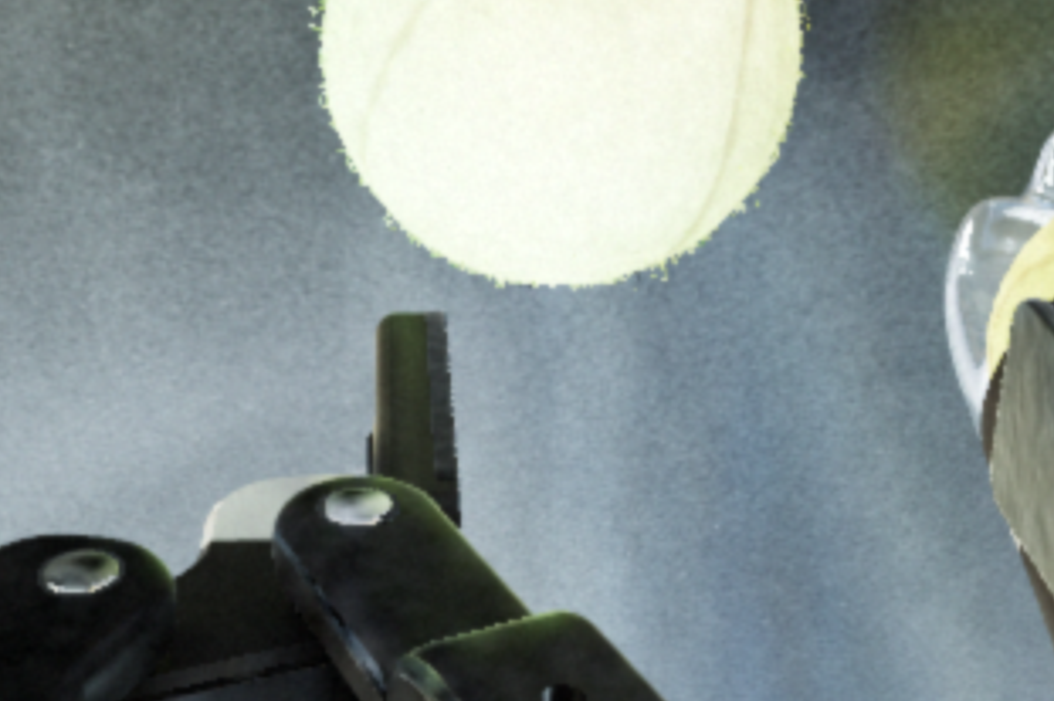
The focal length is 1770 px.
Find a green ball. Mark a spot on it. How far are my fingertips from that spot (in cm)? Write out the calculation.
Where the fingertips would meet: pixel (718, 377), depth ≈ 17.4 cm
Green ball: pixel (564, 96), depth ≈ 22.4 cm
Forward = object depth - fingertip depth = 22.4 - 17.4 = 5.0 cm
Right of the fingertips ≈ -1.3 cm
Down from the fingertips ≈ -3.4 cm
Total distance = sqrt(forward^2 + right^2 + down^2) = sqrt(5.0^2 + (-1.3)^2 + (-3.4)^2) = 6.2 cm
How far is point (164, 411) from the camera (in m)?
0.346
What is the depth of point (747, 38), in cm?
23.3
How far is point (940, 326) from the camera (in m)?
0.342
